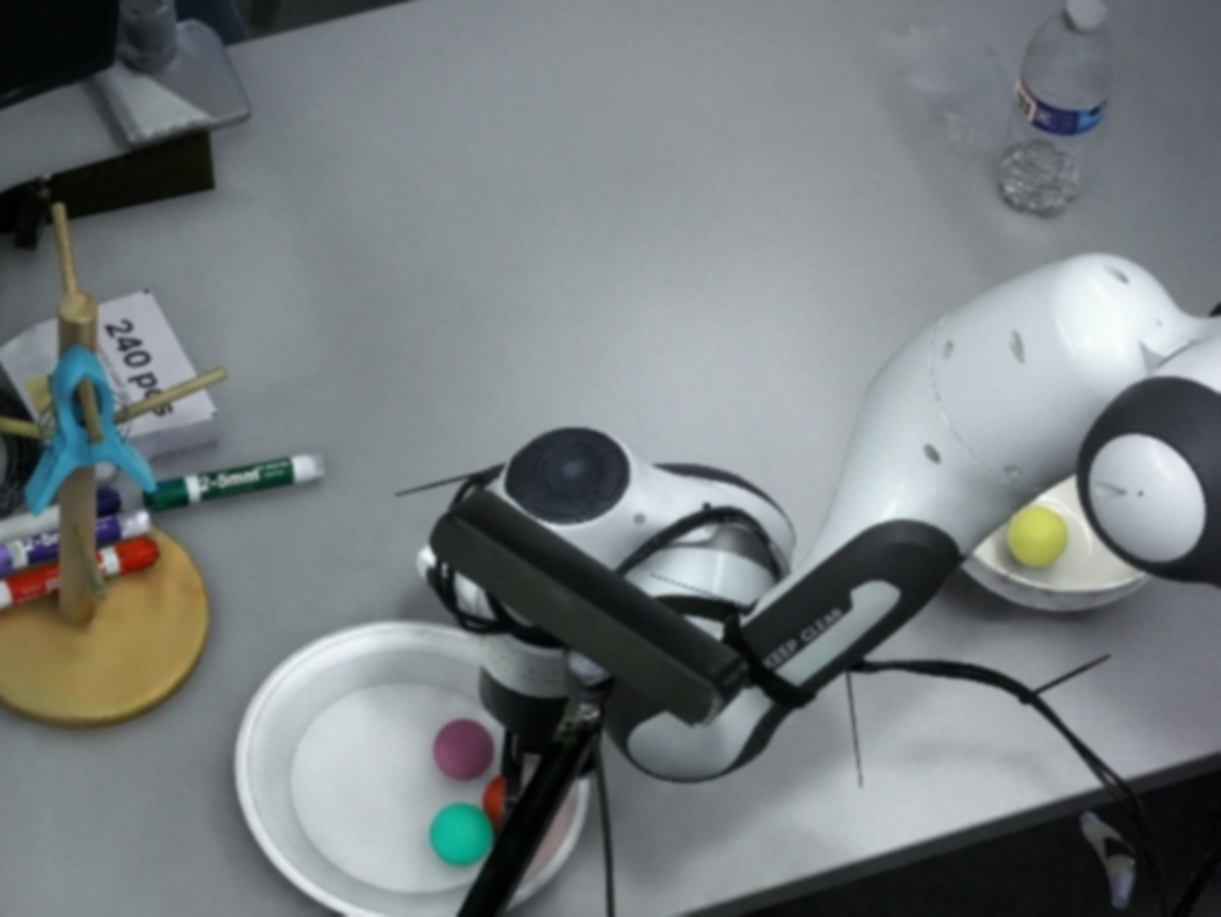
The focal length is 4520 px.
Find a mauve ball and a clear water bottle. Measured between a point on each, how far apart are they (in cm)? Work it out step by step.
Mauve ball: pixel (460, 760), depth ≈ 287.6 cm
Clear water bottle: pixel (1058, 64), depth ≈ 307.3 cm
Difference in the image plane ≈ 61.6 cm
Depth difference = 307.3 - 287.6 = 19.7 cm
Total distance = √(difference in the image plane² + depth difference²) = √(61.6² + 19.7²) = 64.7 cm
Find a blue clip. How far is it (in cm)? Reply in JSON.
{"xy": [39, 488], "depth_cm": 274.3}
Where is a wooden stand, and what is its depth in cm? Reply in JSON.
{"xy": [105, 632], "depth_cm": 294.2}
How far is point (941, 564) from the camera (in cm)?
243.6
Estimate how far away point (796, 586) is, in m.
2.46
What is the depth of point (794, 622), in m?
2.47
